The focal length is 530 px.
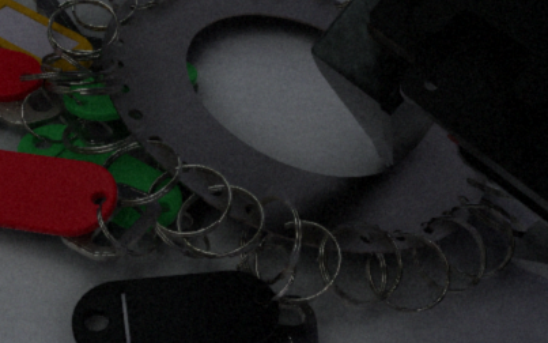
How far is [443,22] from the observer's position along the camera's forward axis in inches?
3.71

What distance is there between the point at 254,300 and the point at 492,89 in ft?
0.23

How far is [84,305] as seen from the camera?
11.8cm

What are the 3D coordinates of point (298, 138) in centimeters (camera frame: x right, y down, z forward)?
(0.8, -1.1, 18.8)

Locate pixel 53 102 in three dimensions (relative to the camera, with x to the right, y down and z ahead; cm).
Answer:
(-6.6, -2.0, 15.5)

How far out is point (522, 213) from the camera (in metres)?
0.20

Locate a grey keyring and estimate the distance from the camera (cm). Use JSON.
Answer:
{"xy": [389, 200], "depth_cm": 16.7}

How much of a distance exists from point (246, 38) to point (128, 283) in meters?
0.12

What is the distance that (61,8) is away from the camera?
0.578 ft

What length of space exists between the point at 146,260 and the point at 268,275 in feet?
0.11

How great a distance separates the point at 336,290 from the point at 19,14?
0.453 ft

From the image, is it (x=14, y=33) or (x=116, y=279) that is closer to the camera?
(x=116, y=279)

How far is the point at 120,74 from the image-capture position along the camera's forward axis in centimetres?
16.4

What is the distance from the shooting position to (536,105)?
0.09 metres

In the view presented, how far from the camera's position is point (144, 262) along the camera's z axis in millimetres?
135

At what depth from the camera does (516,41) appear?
92 mm
